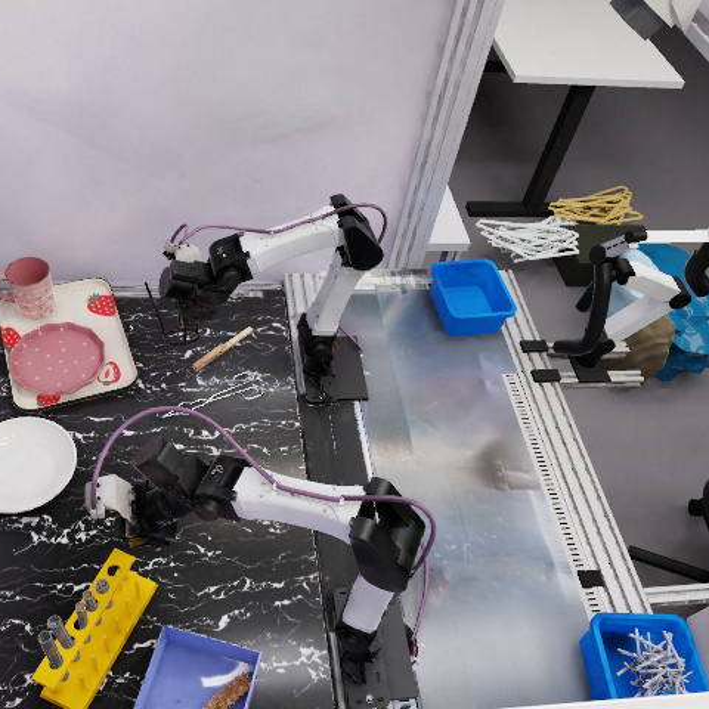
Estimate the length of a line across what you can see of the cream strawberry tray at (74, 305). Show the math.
Actual size ≈ 26.0 cm
Opposite edges: (4, 359), (124, 329)
Size in the image = √((124 - 4)² + (359 - 329)²) = 124 px
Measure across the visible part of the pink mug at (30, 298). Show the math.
Actual size ≈ 13.9 cm
Opposite edges: (10, 263), (42, 318)
Size in the image = √((42 - 10)² + (318 - 263)²) = 64 px
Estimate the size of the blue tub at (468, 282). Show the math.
Actual size ≈ 18.3 cm
Opposite edges: (432, 300), (509, 293)
Size in the image = √((509 - 432)² + (300 - 293)²) = 77 px
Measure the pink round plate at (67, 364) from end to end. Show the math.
Actual size ≈ 19.6 cm
Opposite edges: (8, 363), (104, 355)
Size in the image = √((104 - 8)² + (363 - 355)²) = 96 px
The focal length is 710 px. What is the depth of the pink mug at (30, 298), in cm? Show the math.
Distance = focal length × actual size / size in the image = 710 × 13.9 / 64 = 154.2 cm
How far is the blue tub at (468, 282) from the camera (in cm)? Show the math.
Distance = focal length × actual size / size in the image = 710 × 18.3 / 77 = 168.7 cm
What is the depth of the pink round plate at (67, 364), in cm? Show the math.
Distance = focal length × actual size / size in the image = 710 × 19.6 / 96 = 145.0 cm
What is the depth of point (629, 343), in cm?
250.0
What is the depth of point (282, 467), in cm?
144.9
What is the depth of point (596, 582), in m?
1.35
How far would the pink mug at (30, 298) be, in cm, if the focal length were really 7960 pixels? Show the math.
Distance = focal length × actual size / size in the image = 7960 × 13.9 / 64 = 1728.8 cm
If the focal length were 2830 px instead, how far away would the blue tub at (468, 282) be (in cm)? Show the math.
Distance = focal length × actual size / size in the image = 2830 × 18.3 / 77 = 672.6 cm
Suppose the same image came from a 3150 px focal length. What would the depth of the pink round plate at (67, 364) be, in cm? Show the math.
Distance = focal length × actual size / size in the image = 3150 × 19.6 / 96 = 643.1 cm
